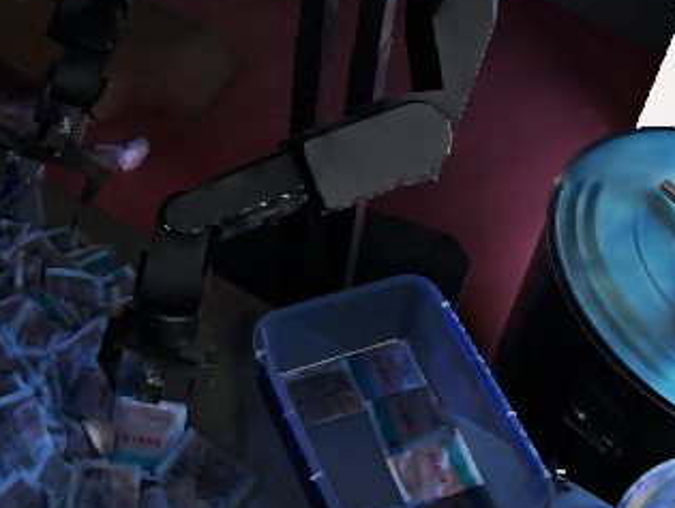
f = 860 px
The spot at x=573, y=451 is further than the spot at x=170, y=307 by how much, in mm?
369

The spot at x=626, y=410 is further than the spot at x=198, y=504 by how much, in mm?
158

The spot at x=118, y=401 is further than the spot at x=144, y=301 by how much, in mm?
140

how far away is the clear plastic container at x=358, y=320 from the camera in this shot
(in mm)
1094

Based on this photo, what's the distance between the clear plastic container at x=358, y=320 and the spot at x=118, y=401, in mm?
321

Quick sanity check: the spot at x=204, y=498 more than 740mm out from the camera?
Yes

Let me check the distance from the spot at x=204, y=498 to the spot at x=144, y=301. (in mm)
256

